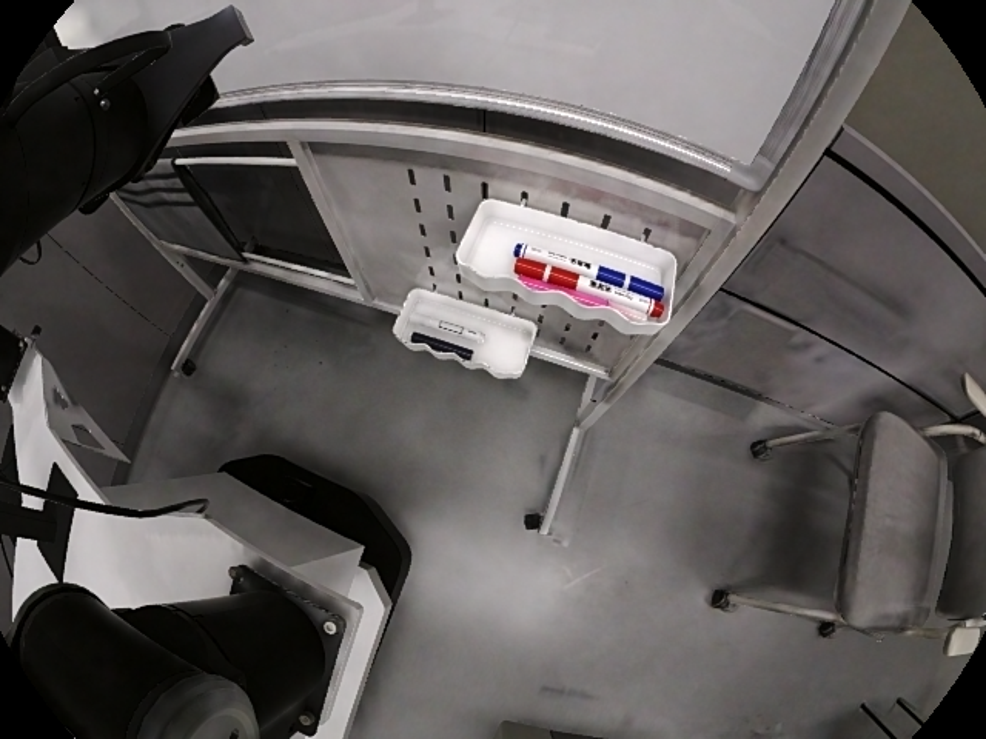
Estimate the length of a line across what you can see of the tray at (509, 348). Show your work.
Real span ≈ 20.0 cm
Edge pixels: (402, 309), (529, 350)
Span in the image = √((529 - 402)² + (350 - 309)²) = 133 px
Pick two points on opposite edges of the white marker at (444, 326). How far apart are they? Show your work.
Real span ≈ 11.7 cm
Edge pixels: (410, 316), (485, 338)
Span in the image = √((485 - 410)² + (338 - 316)²) = 78 px
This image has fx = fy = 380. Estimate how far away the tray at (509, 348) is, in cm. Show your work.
Distance from the camera = focal length · real span / span in the image = 380 · 20.0 / 133 = 57.1 cm
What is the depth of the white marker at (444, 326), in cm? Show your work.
Distance from the camera = focal length · real span / span in the image = 380 · 11.7 / 78 = 57.0 cm
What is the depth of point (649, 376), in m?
1.01
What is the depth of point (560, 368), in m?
1.02
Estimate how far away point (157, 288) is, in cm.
85.5
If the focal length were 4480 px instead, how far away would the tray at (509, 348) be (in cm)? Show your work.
Distance from the camera = focal length · real span / span in the image = 4480 · 20.0 / 133 = 673.7 cm
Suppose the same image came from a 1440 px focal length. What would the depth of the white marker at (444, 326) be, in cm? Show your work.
Distance from the camera = focal length · real span / span in the image = 1440 · 11.7 / 78 = 216.0 cm
